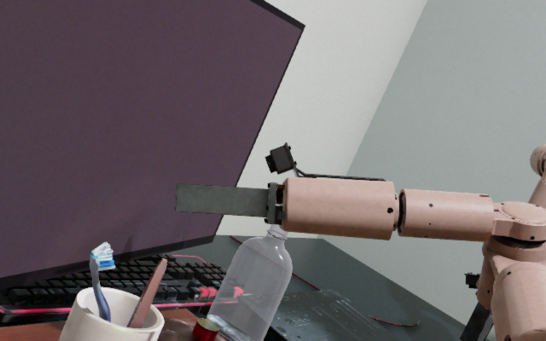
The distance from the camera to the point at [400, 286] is 64 inches.
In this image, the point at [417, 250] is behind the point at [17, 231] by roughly 43 inches.
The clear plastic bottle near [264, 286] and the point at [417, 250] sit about 33 inches from each other.
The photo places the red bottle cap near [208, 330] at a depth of 34 inches.
